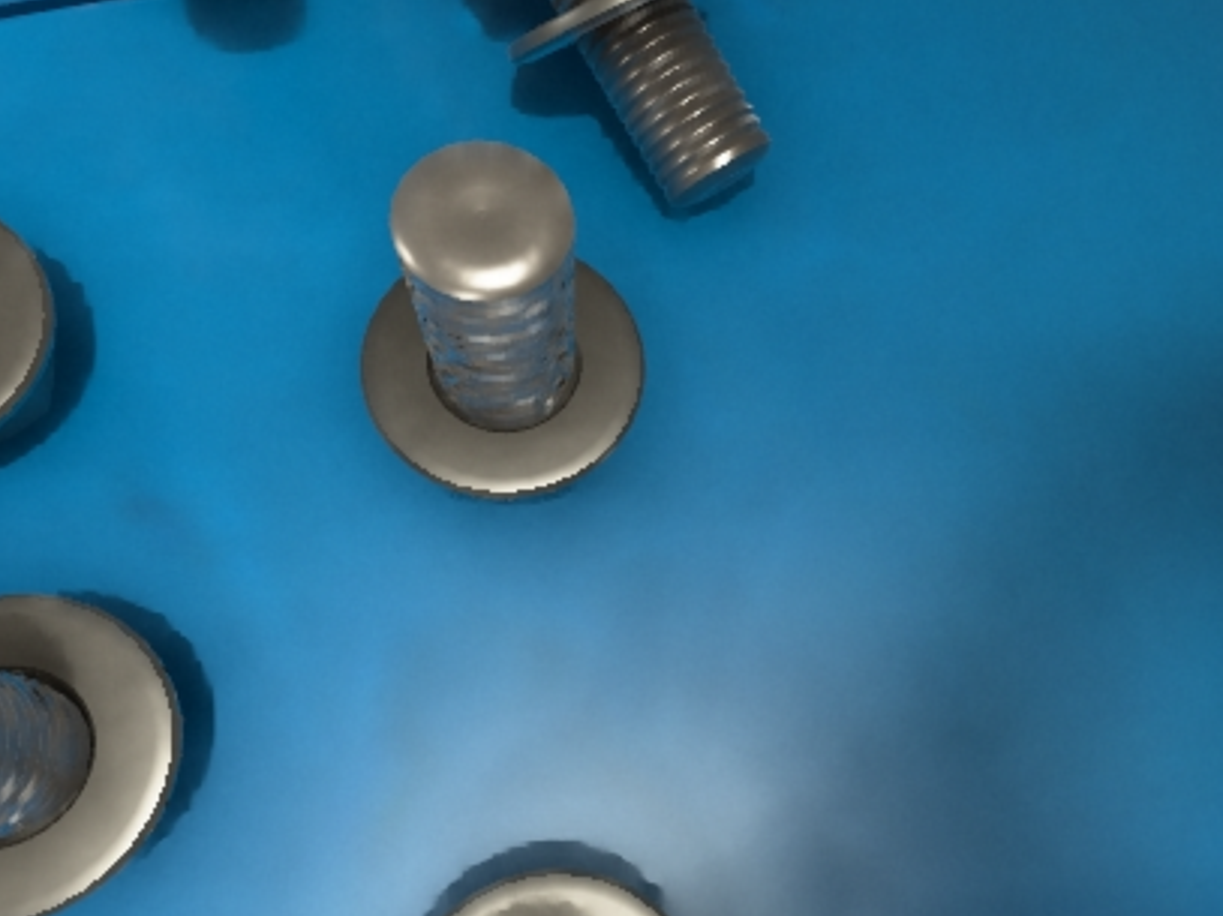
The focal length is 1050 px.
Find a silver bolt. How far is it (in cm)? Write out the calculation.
Pixel: (518, 289)
Edge pixels: (408, 286), (573, 283)
Span in pixels = √((573 − 408)² + (286 − 283)²) = 165 px
True span ≈ 1.5 cm
Distance = focal length × true span ÷ span in pixels = 1050 × 1.5 ÷ 165 = 9.5 cm
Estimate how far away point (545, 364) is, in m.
0.11
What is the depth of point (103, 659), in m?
0.11
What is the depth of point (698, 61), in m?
0.13
